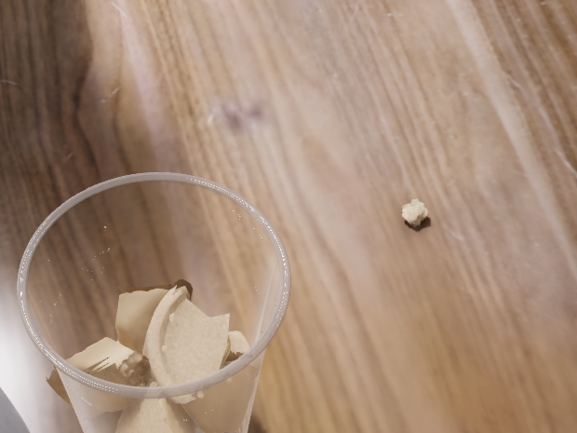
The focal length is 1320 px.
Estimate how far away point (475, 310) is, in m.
0.596
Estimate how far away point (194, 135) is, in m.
0.656
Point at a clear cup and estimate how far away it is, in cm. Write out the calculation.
Location: (186, 221)
Endpoints: (60, 389), (290, 266)
Size in pixels = sqrt((290 - 60)**2 + (389 - 266)**2) = 261 px
Real size ~ 9.3 cm
Depth = focal length * real size / size in pixels = 1320 * 9.3 / 261 = 47.0 cm
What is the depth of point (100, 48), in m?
0.691
